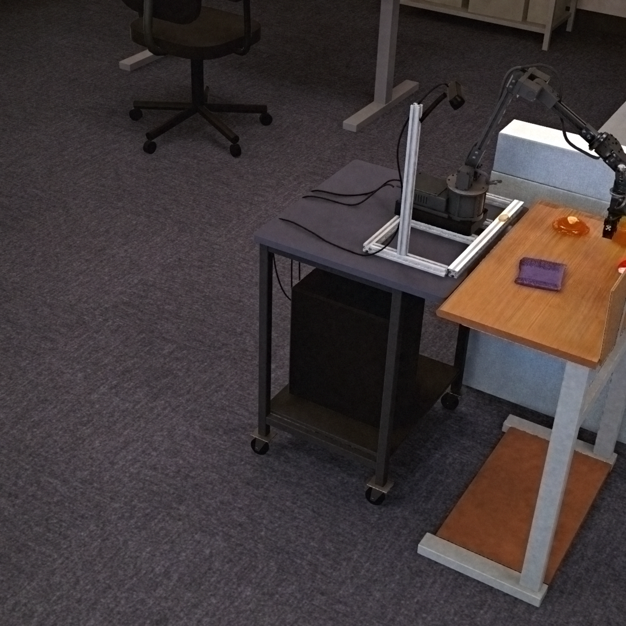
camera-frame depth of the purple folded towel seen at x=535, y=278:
2.22 meters.
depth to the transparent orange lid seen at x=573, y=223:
2.43 meters.
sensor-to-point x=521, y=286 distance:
2.22 meters.
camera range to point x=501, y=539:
2.52 meters.
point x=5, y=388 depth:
3.00 meters.
